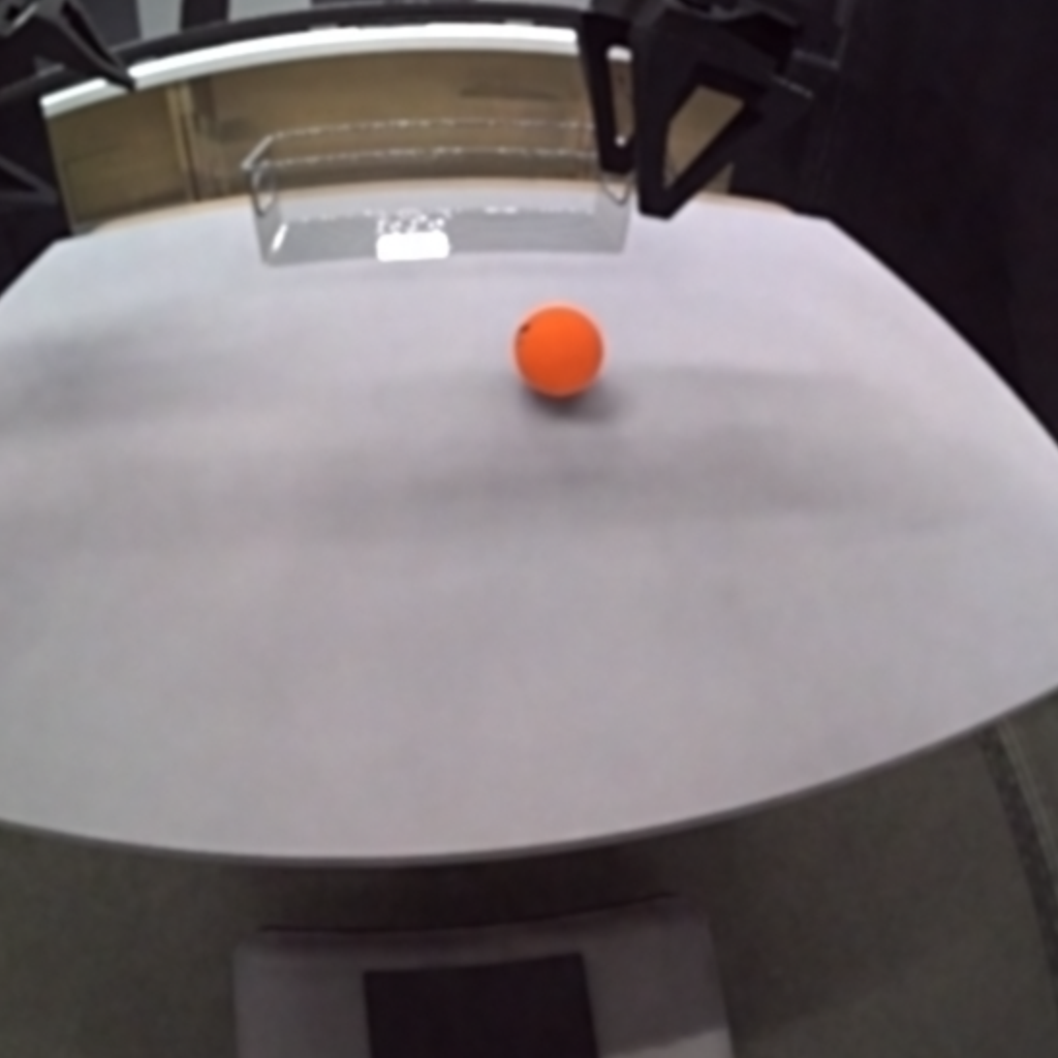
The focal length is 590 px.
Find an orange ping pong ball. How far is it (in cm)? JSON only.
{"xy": [570, 357], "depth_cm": 23.7}
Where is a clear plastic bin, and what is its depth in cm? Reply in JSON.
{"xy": [415, 186], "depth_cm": 32.3}
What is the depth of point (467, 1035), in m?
0.364
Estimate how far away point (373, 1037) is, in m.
0.357
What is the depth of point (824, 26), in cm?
12.2
